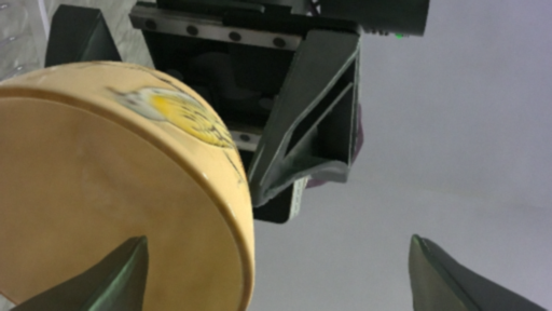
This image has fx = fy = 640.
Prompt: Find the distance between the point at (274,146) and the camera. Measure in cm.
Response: 23.4 cm

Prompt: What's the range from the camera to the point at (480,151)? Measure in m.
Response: 0.876 m

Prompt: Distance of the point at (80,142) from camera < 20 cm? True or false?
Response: false

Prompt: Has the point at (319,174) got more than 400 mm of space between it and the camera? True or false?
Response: false

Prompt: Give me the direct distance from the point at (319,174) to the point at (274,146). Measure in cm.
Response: 10.3 cm

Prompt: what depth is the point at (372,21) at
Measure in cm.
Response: 34.6 cm

